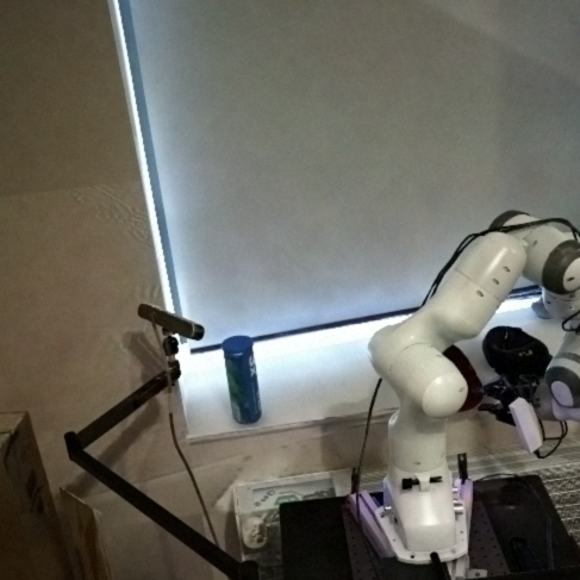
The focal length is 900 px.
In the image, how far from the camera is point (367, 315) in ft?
8.407

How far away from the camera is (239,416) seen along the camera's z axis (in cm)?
220.4

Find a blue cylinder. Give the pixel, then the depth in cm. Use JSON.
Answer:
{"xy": [249, 400], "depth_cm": 218.5}

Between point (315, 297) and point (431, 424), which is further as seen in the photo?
point (315, 297)

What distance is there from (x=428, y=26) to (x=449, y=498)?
120.6 centimetres

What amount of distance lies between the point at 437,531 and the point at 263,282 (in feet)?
3.211

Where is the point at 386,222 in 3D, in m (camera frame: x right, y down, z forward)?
(0.263, -0.185, 2.450)

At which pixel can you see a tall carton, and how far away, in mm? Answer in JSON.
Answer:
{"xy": [17, 561], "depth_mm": 1938}

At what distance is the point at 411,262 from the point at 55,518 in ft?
3.789

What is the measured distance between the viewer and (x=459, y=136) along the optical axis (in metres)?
2.401

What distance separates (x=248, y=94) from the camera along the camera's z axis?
2268mm

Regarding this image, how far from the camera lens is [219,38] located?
2.214 meters

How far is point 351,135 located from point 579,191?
705 mm

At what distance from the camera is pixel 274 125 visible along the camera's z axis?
2.304 metres

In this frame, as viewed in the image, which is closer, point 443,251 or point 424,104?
point 424,104

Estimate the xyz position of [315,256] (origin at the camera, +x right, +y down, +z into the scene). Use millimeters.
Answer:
(68, -90, 2448)

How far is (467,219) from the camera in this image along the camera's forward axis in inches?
98.55

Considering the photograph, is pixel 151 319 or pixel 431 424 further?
pixel 151 319

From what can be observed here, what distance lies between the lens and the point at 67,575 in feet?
6.983
